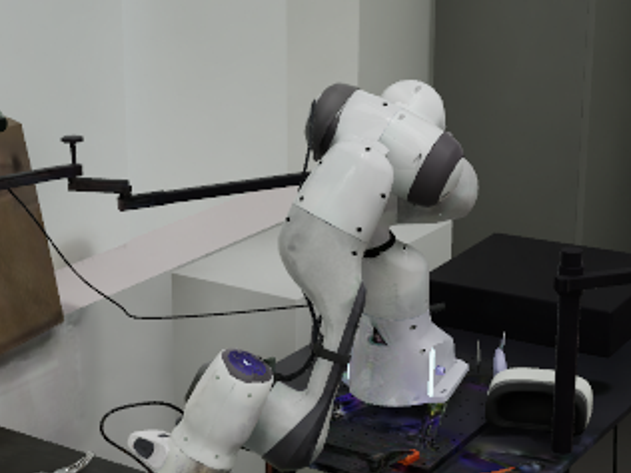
farther from lens, point column 520, row 274 or point column 566, row 394 ... point column 520, row 274
the headset @ column 506, row 410 depth estimate (centimetres) ... 241
range to point column 312, row 256 (centimetres) ... 188
point column 302, row 202 distance to camera (centimetres) ... 190
